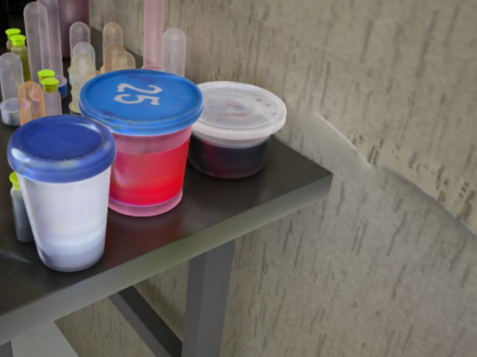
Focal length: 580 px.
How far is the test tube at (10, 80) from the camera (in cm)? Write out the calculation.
Actual span ≈ 6.1 cm
Opposite edges: (10, 52), (12, 113)
Span in pixels = √((12 − 10)² + (113 − 52)²) = 61 px
Depth = focal length × actual span ÷ span in pixels = 580 × 6.1 ÷ 61 = 58.0 cm
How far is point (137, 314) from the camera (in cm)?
89.5
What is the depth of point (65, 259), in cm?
41.7
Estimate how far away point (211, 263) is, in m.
0.624
